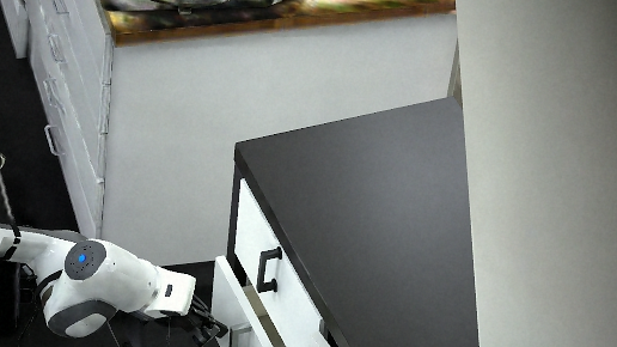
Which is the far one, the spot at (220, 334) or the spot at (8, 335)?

The spot at (8, 335).

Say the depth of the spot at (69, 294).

Roughly 13.3 feet.

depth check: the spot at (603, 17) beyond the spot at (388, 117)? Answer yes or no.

No.

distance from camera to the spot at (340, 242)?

Roughly 13.2 feet.

